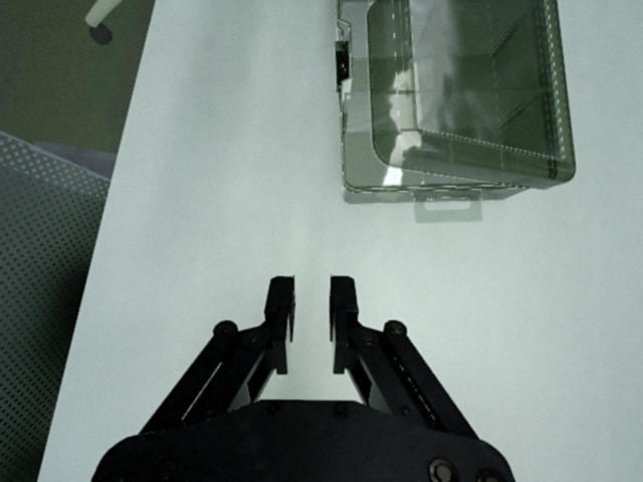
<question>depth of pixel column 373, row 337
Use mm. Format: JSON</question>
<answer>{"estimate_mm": 105}</answer>
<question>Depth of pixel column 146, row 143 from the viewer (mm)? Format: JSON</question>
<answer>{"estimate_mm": 234}</answer>
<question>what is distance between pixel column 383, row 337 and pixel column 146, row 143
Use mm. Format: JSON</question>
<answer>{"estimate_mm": 210}</answer>
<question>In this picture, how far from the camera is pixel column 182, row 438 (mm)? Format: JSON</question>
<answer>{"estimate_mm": 79}</answer>
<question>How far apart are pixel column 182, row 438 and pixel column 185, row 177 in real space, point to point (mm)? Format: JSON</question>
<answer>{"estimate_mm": 185}</answer>
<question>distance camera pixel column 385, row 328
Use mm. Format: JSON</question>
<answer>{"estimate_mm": 109}</answer>
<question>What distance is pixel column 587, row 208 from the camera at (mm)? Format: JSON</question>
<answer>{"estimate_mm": 227}</answer>
